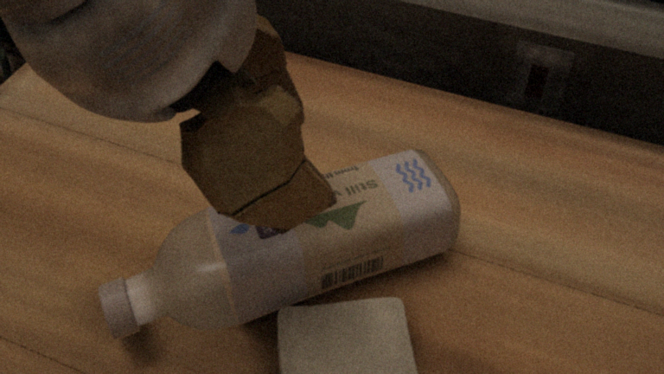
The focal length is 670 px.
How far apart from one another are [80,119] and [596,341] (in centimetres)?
39.0

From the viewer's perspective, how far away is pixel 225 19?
0.235 metres

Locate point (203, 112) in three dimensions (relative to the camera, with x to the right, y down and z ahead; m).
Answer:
(-0.050, -0.029, 0.265)

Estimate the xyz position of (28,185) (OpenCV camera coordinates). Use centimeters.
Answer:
(-20.9, -0.1, 46.6)

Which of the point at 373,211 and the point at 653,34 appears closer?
the point at 373,211

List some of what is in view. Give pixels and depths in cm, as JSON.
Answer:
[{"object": "white bottle", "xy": [332, 245], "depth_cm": 37.8}]

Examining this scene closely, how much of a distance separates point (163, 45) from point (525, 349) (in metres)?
0.273

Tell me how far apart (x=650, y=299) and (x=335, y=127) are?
243mm

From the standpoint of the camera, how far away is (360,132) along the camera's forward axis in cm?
50.5

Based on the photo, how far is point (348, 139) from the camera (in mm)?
499

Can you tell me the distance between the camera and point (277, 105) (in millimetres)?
266

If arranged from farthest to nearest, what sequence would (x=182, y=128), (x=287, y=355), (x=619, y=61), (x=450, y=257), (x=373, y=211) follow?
1. (x=619, y=61)
2. (x=450, y=257)
3. (x=373, y=211)
4. (x=287, y=355)
5. (x=182, y=128)

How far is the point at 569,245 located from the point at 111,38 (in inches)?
12.86

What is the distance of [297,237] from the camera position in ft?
1.229

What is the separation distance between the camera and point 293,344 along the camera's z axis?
36.5 cm

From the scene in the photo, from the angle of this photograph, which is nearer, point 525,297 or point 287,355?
point 287,355

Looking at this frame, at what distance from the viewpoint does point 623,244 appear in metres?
0.439

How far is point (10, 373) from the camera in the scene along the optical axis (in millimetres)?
375
